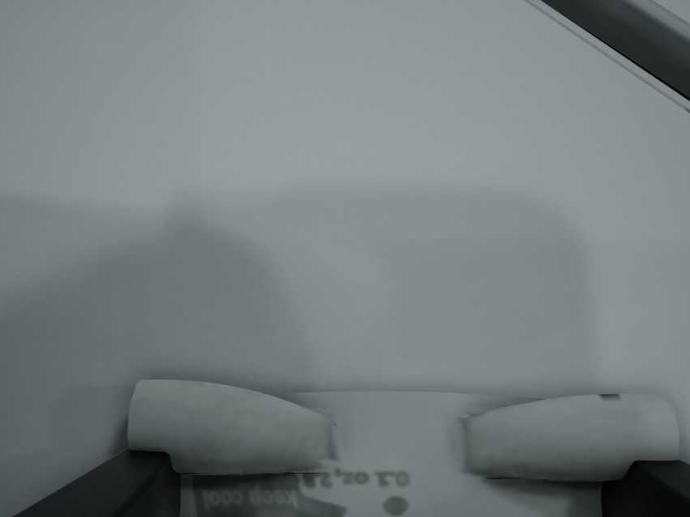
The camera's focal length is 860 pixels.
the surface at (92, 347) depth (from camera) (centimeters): 12.0
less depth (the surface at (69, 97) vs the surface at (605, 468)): surface at (605, 468)
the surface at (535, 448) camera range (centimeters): 10.3
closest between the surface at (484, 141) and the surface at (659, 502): surface at (659, 502)
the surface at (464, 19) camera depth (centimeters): 14.2
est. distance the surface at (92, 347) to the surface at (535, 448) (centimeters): 6.1
